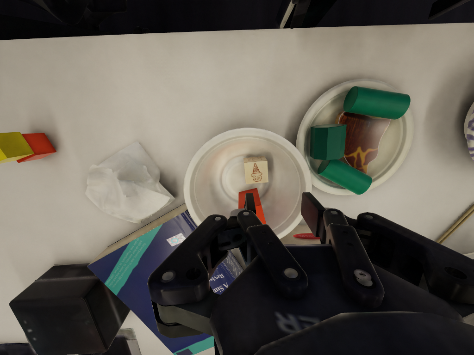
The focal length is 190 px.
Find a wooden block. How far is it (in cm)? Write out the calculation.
Pixel: (256, 171)
Edges: (244, 171), (267, 169)
Span in pixels = √((267 − 244)² + (171 − 169)²) = 23 px
Actual span ≈ 3.0 cm
Depth = focal length × actual span ÷ span in pixels = 190 × 3.0 ÷ 23 = 24.8 cm
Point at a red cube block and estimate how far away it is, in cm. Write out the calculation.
Pixel: (40, 152)
Edges: (32, 133), (37, 159)
Span in pixels = √((37 − 32)² + (159 − 133)²) = 26 px
Actual span ≈ 3.7 cm
Depth = focal length × actual span ÷ span in pixels = 190 × 3.7 ÷ 26 = 27.0 cm
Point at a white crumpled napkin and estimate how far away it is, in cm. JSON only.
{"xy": [136, 193], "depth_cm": 23.2}
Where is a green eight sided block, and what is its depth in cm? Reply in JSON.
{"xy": [328, 136], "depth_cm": 22.2}
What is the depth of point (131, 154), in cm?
27.3
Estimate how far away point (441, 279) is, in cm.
7.2
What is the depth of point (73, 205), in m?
0.300
